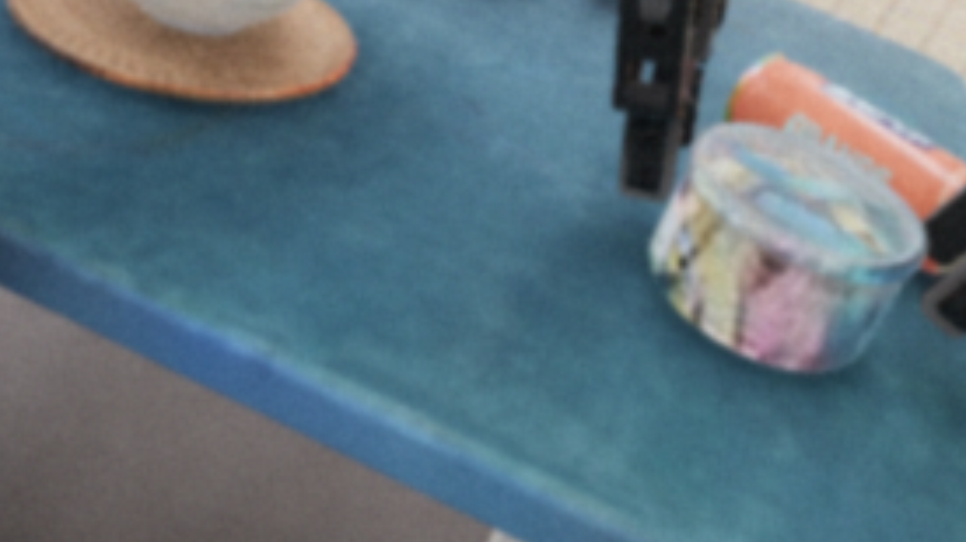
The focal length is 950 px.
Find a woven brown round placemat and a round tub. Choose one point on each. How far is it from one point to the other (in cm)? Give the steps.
Woven brown round placemat: at (61, 1), depth: about 43.0 cm
Round tub: at (726, 274), depth: about 37.3 cm
Offset across the image: about 31.6 cm
Depth offset = 43.0 - 37.3 = 5.7 cm
Total distance = sqrt(offset across the image^2 + depth offset^2) = sqrt(31.6^2 + 5.7^2) = 32.1 cm
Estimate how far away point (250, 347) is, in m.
0.303
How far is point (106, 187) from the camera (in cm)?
34.4
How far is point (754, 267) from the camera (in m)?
0.366
